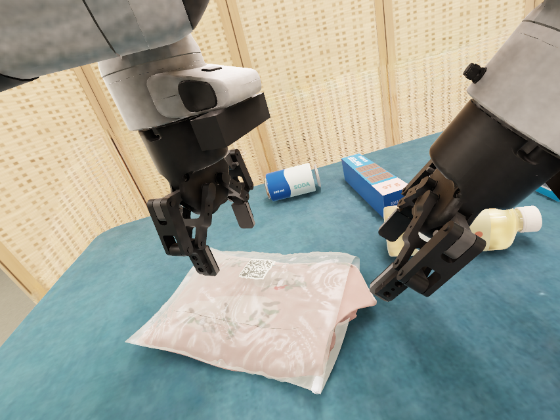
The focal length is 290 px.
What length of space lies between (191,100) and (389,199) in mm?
358

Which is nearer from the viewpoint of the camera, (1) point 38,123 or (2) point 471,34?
(1) point 38,123

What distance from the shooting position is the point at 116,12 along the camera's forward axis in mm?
154

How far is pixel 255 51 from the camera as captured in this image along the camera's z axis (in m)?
0.964

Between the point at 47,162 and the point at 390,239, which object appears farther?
the point at 47,162

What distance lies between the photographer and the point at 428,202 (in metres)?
0.223

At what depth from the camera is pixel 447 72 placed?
3.419 ft

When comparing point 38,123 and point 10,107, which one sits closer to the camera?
point 10,107

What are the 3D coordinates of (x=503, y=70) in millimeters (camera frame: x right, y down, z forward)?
(133, -83, 166)

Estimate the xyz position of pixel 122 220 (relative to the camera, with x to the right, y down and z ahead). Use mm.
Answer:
(-558, 38, 1067)

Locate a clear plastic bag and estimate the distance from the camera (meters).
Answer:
(297, 313), 0.310 meters

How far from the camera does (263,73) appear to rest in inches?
39.13

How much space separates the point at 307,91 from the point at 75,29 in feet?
3.149

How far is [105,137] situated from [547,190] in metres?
1.203

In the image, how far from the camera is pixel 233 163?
0.363 m

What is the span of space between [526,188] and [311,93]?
0.945 meters

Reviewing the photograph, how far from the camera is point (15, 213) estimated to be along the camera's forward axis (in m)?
0.770

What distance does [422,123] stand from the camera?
1.118 m
